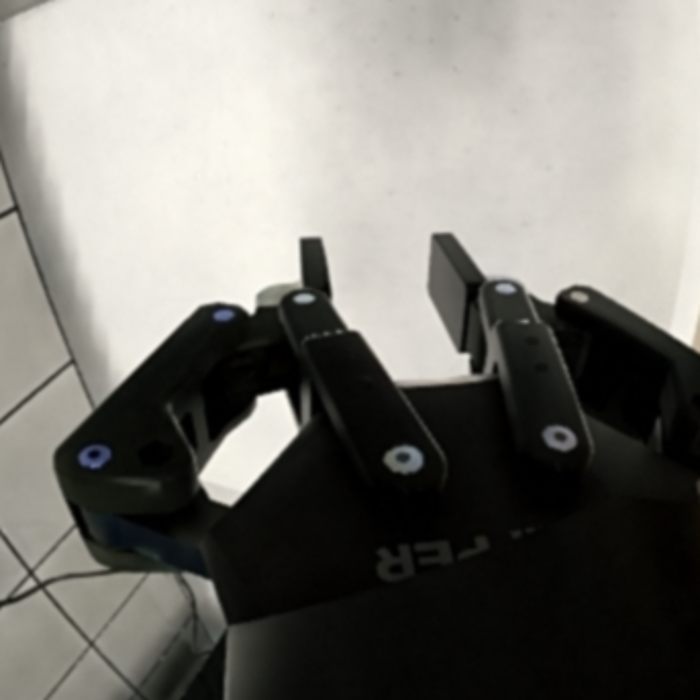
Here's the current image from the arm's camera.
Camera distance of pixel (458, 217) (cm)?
34.9 centimetres
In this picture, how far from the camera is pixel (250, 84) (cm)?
33.8 centimetres
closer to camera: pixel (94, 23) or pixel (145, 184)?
pixel (94, 23)
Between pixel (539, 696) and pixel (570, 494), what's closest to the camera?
pixel (539, 696)
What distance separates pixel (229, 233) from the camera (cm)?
41.8 centimetres
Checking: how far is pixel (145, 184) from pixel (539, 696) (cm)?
45.5 centimetres
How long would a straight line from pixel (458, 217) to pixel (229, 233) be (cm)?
18.1 centimetres
